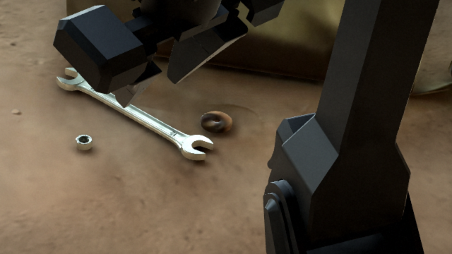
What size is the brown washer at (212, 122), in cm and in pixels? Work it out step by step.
True size ≈ 2.6 cm
Opposite edges: (200, 122), (232, 122)
Size in the image = 232 - 200 = 32 px
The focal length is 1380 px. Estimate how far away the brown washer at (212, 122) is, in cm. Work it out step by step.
Distance from the camera = focal length × true size / size in the image = 1380 × 2.6 / 32 = 112.1 cm
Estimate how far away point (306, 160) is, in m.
0.820
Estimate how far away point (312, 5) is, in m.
1.133
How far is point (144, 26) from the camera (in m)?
0.997
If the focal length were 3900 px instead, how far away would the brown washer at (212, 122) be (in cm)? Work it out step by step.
Distance from the camera = focal length × true size / size in the image = 3900 × 2.6 / 32 = 316.9 cm
